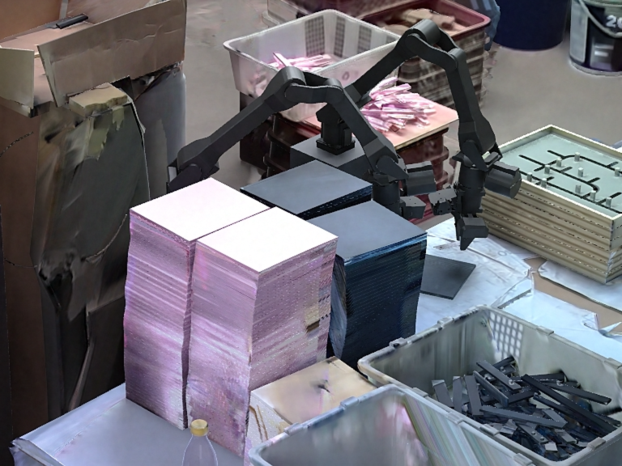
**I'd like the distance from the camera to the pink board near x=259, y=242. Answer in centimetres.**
344

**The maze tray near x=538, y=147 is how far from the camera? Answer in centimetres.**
439

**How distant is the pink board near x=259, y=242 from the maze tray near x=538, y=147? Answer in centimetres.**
115

